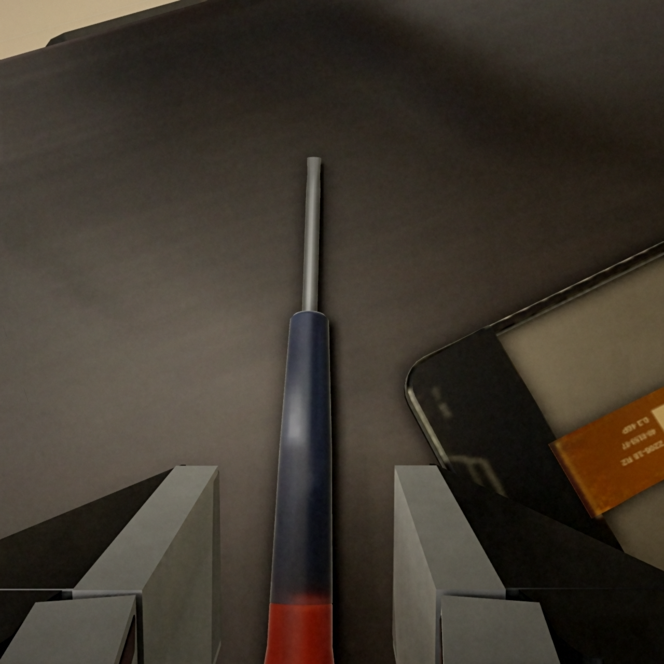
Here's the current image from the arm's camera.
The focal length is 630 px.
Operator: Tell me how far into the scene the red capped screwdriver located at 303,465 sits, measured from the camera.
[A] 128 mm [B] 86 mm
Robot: A
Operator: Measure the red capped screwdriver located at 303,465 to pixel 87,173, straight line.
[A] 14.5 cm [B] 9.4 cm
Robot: B
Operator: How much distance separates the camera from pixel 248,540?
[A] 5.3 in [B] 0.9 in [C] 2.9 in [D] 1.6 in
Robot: A
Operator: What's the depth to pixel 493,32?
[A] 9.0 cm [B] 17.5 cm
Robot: B
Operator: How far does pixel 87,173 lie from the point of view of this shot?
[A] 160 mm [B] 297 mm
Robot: A
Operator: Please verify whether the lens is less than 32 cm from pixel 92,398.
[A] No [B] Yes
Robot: B
